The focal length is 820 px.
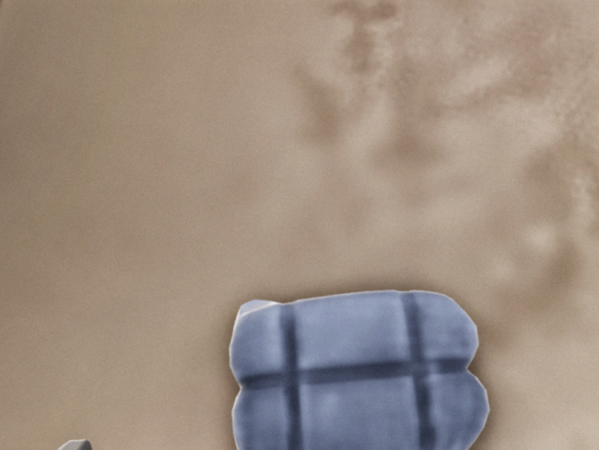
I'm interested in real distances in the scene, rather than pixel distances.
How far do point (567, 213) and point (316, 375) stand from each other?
0.070 metres

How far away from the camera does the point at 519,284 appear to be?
0.584 feet

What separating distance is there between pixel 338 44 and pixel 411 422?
9.6cm

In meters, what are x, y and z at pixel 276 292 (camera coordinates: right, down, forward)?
(-0.005, 0.015, 0.179)

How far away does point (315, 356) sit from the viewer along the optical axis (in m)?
0.158

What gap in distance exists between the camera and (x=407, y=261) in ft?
0.593

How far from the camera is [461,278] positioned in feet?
0.587

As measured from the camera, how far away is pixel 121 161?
0.630 ft

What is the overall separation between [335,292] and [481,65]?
68 millimetres

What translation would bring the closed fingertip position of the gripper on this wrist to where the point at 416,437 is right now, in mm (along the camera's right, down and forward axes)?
(15, 9, 40)

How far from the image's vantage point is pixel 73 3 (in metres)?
0.208

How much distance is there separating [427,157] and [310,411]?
68 mm

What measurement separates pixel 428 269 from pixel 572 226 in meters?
0.034

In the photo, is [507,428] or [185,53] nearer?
[507,428]

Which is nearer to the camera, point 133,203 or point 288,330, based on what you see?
point 288,330

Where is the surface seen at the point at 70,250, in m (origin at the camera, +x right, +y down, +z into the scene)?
(-0.051, 0.006, 0.184)

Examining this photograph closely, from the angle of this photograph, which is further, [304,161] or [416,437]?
[304,161]

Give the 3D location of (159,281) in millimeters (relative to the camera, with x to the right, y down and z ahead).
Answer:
(-31, 13, 181)

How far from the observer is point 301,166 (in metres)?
0.190

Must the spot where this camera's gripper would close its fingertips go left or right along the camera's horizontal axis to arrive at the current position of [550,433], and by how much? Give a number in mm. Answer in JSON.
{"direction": "right", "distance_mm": 44}

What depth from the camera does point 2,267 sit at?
0.600ft

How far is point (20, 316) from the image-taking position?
7.04 inches

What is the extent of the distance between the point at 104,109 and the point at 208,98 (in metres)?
0.025

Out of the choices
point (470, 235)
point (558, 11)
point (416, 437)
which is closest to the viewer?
point (416, 437)

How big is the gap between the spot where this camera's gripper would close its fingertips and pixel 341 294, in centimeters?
5.6

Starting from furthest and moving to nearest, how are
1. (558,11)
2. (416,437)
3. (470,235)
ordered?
1. (558,11)
2. (470,235)
3. (416,437)
